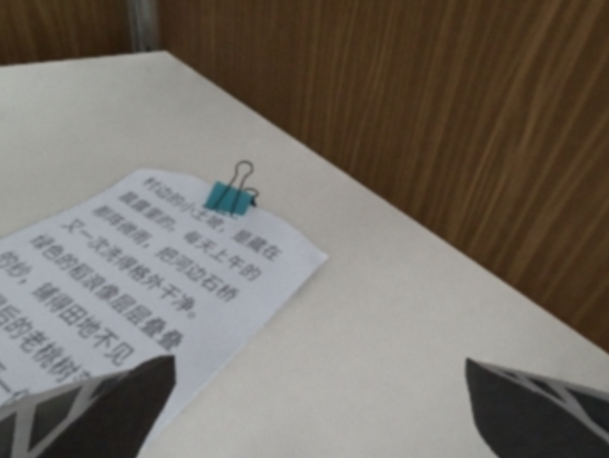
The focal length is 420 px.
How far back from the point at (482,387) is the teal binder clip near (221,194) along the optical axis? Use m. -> approx. 0.294 metres
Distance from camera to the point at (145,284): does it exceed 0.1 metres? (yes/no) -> yes
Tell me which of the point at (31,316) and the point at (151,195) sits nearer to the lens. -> the point at (31,316)
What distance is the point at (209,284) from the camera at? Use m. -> approx. 0.328 metres
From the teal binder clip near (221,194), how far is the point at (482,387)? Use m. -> approx. 0.326 metres
